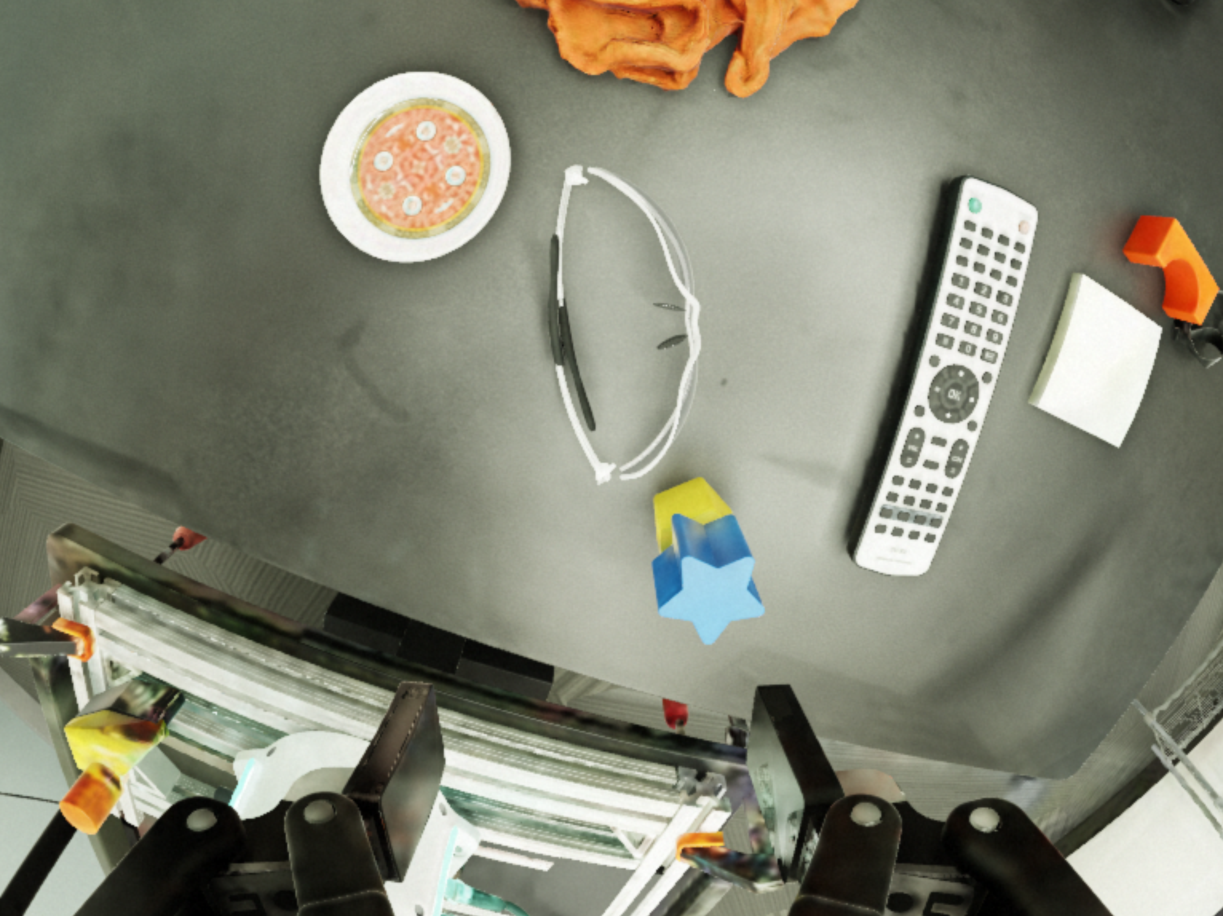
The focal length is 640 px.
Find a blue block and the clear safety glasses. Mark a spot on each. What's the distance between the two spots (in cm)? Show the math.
Blue block: pixel (724, 556), depth ~ 24.7 cm
Clear safety glasses: pixel (679, 414), depth ~ 25.6 cm
Offset in the image plane ~ 5.9 cm
Depth offset = 25.6 - 24.7 = 0.9 cm
Distance = sqrt(offset in the image plane**2 + depth offset**2) = sqrt(5.9**2 + 0.9**2) = 6.0 cm
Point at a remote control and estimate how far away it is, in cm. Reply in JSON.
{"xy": [939, 363], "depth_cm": 26.6}
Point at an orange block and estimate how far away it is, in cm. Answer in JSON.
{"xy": [1143, 241], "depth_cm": 24.2}
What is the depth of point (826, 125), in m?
0.246
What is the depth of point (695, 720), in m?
1.457
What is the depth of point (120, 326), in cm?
27.7
